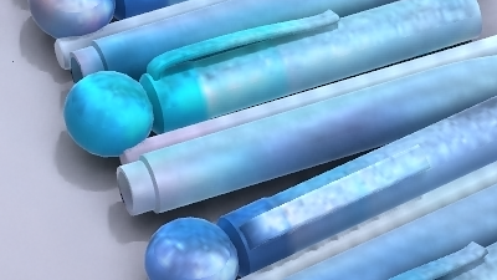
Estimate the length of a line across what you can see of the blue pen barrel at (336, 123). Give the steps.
True span ≈ 1.1 cm
Endpoints: (329, 98), (346, 155)
Span in pixels = √((346 - 329)² + (155 - 98)²) = 59 px
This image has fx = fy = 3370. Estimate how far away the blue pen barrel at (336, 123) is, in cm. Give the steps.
Depth = focal length · true span / span in pixels = 3370 · 1.1 / 59 = 62.8 cm
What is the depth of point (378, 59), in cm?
63.2
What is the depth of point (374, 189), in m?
0.60
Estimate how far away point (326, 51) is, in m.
0.63
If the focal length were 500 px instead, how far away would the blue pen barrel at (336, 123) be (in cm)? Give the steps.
Depth = focal length · true span / span in pixels = 500 · 1.1 / 59 = 9.3 cm
